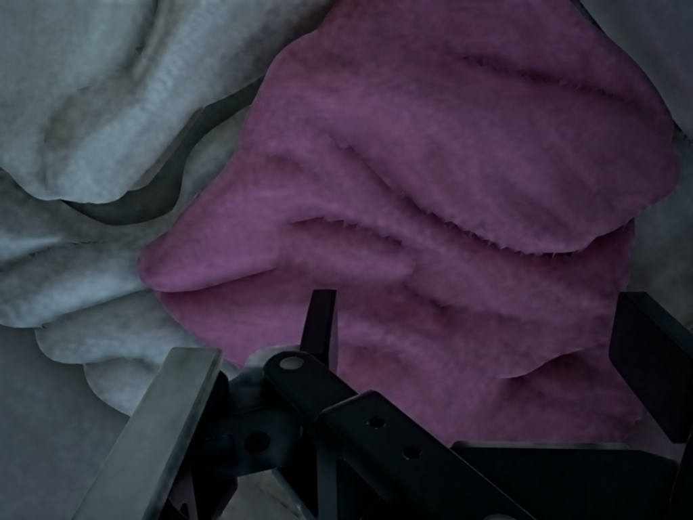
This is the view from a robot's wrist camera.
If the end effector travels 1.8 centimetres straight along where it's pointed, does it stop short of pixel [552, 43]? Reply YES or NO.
YES
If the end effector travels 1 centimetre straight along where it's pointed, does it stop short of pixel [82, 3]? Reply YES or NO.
YES
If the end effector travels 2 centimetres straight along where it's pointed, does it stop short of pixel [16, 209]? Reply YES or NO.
YES
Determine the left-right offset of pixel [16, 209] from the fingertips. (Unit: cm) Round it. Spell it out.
left: seventeen centimetres
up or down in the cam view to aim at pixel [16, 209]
up
